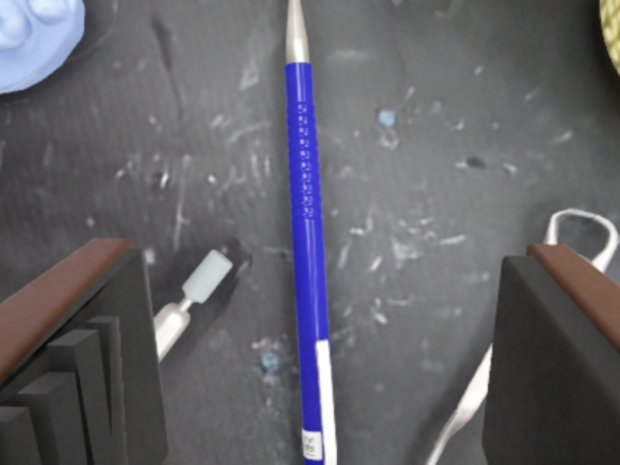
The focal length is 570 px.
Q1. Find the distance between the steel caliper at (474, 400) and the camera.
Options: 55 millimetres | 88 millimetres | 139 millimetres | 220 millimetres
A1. 139 millimetres

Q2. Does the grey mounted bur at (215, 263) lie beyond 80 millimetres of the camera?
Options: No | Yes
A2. Yes

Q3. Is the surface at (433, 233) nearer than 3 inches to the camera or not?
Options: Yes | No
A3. No

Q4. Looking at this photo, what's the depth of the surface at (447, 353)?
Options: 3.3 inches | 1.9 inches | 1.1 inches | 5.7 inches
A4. 5.7 inches

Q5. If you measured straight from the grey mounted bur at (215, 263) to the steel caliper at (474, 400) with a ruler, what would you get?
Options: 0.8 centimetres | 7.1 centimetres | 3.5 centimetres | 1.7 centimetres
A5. 7.1 centimetres

